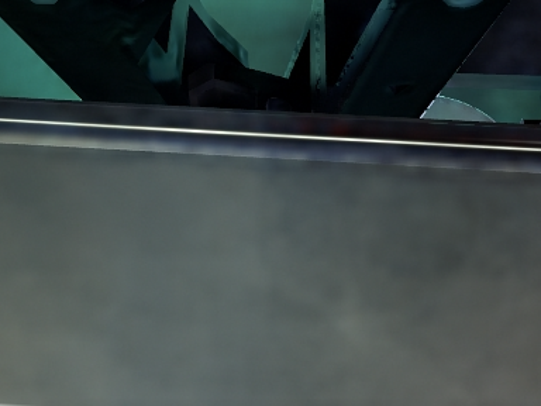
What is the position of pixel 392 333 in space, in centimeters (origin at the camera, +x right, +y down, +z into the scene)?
(1.1, 1.2, 6.5)

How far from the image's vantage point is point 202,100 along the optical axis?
126mm

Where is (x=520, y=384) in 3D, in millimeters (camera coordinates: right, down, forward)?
(25, 18, 70)

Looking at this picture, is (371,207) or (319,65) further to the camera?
(319,65)

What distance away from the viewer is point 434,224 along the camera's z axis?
0.053m

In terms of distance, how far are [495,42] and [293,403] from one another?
6.5 cm

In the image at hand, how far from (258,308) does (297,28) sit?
0.371 ft

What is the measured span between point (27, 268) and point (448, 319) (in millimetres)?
37

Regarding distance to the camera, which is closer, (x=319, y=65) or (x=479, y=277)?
(x=479, y=277)

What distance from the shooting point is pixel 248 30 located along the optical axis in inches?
6.50

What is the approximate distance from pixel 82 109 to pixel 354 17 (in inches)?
2.83

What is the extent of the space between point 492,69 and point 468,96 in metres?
0.071

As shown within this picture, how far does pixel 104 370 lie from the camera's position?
0.074m

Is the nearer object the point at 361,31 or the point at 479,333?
the point at 479,333

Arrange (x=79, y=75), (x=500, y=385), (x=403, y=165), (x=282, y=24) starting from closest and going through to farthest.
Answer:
(x=403, y=165) → (x=500, y=385) → (x=79, y=75) → (x=282, y=24)

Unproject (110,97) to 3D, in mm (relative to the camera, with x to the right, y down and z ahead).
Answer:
(-23, -15, 101)

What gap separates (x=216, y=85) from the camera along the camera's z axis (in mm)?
125

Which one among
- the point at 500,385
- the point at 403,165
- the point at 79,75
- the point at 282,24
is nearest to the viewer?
the point at 403,165

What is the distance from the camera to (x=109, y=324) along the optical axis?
0.067 metres

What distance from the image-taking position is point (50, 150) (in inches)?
1.95

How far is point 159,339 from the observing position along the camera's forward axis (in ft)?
0.223

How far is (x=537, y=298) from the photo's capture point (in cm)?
5.9
